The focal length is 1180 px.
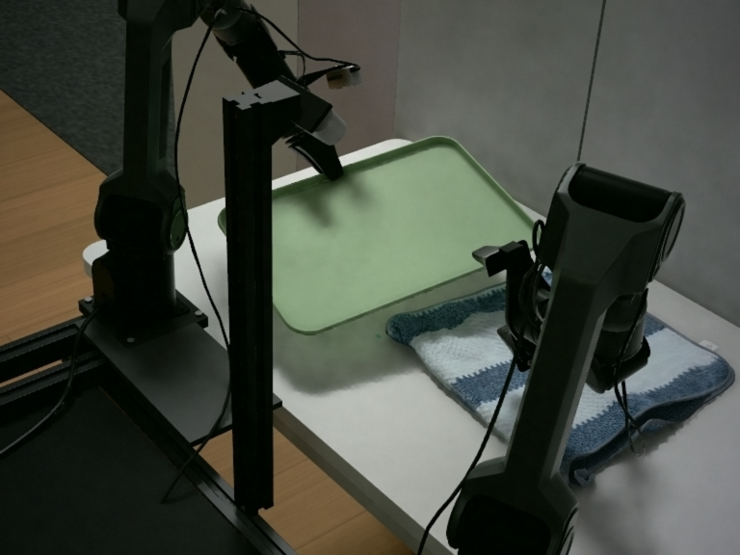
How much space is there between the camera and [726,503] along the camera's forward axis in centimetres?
129.9

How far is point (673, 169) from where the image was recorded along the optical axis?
158.9 centimetres

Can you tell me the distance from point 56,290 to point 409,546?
1799 mm

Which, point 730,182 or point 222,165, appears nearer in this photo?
point 730,182

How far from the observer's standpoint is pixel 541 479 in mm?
961

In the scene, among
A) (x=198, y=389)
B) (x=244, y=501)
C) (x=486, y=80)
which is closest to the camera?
(x=244, y=501)

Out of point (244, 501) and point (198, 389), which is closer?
point (244, 501)

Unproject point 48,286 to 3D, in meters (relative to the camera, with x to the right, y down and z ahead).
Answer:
(-0.790, 0.023, 2.898)

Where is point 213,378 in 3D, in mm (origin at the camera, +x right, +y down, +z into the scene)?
(-179, 115, 1346)

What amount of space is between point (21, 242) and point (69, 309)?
34.6 cm

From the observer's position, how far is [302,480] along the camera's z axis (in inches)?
93.37

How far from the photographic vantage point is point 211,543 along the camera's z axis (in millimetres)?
1187

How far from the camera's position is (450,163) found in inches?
65.54

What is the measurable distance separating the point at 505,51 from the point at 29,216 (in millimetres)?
1805

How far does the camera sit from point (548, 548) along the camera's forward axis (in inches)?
37.86

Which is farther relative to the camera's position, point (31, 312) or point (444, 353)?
point (31, 312)

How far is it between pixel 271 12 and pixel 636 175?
97.4 centimetres

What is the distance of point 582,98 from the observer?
167.6 centimetres

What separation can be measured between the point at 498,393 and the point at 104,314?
0.482 meters

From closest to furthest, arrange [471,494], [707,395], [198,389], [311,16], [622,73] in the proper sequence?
[471,494]
[198,389]
[707,395]
[622,73]
[311,16]

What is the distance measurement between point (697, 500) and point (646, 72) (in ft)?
1.922

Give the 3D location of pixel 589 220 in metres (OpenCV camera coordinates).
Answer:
(0.172, -0.045, 0.927)

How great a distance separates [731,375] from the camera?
1485 millimetres
